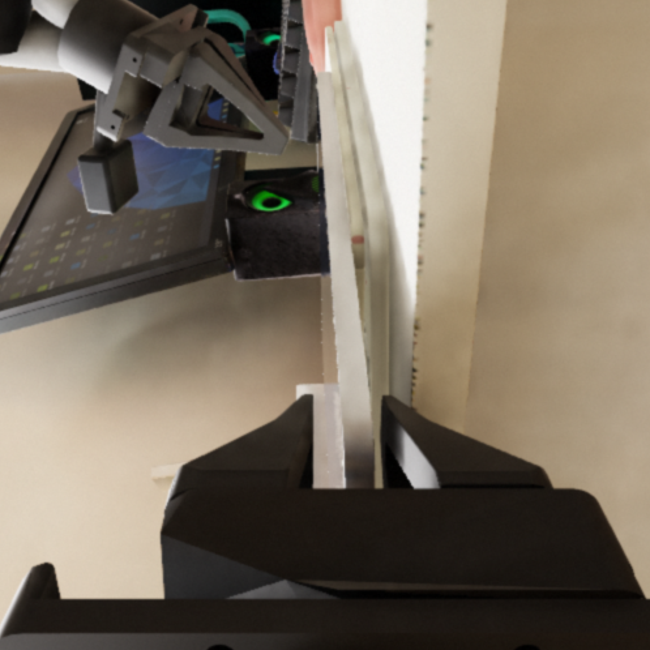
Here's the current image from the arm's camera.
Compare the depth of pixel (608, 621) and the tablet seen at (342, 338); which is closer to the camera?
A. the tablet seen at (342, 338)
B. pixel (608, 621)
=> B
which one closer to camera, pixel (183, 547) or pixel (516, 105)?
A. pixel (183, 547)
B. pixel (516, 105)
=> A
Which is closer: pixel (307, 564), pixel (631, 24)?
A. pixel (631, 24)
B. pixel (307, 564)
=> B
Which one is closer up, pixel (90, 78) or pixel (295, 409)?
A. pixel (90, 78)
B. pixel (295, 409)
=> B
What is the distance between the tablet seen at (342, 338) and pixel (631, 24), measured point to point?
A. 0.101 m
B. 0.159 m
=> A
